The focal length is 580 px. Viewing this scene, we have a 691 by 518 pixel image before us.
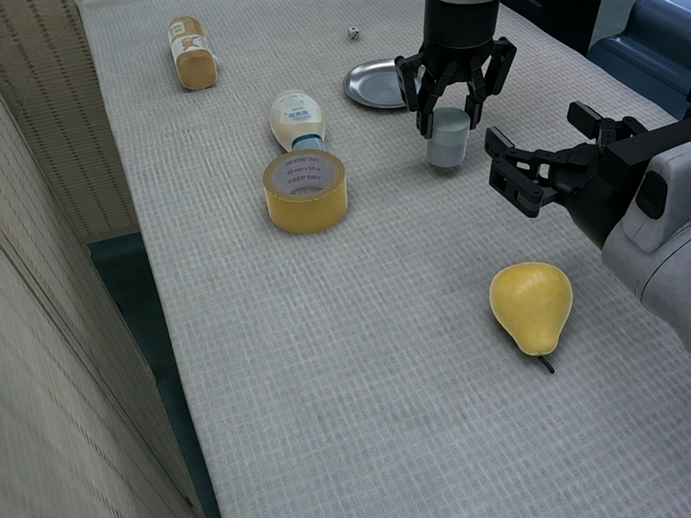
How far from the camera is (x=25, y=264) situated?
0.57 meters

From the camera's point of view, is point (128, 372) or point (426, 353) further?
point (128, 372)

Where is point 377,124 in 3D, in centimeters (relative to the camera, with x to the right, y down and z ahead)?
(4.5, -19.1, 82.6)

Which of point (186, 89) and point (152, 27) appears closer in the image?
point (186, 89)

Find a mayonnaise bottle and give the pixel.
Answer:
[287, 127]

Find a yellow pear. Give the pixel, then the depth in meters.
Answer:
[539,308], 0.519 meters

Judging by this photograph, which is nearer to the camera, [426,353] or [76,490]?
[76,490]

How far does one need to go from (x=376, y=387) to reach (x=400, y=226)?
0.21m

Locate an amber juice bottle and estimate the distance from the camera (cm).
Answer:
[189, 71], 89.0 cm

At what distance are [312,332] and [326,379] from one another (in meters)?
0.06

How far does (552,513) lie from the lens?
1.495 ft

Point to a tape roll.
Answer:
(287, 209)

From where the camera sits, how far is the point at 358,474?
48.5cm

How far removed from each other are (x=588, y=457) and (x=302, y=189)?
1.445 ft

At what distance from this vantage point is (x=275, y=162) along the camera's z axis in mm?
695

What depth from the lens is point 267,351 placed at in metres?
0.57

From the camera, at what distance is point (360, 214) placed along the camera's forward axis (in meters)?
0.70

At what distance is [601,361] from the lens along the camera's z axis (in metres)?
0.55

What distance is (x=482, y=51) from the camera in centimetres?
63.2

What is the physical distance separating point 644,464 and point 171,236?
0.54m

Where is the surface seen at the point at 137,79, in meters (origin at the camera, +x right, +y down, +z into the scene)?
(-0.339, -0.294, 0.951)
